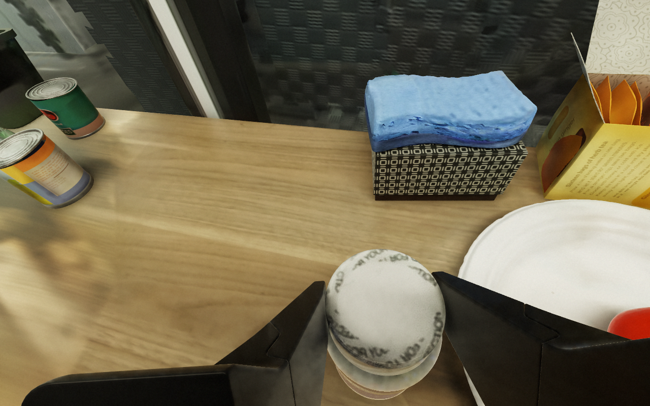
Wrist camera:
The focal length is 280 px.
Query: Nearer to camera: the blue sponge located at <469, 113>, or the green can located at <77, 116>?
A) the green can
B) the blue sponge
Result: B
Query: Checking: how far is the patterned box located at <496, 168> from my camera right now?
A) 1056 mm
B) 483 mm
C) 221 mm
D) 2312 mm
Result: C
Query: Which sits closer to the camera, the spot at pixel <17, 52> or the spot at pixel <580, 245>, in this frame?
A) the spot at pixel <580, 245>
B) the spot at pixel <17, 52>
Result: A
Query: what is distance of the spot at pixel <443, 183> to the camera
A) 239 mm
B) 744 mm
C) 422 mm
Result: A
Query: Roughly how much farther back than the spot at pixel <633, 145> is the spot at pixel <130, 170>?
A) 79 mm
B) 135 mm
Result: B
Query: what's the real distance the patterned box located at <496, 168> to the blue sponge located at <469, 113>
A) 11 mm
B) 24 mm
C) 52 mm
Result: C
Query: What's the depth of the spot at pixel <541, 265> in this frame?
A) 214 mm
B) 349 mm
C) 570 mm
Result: A
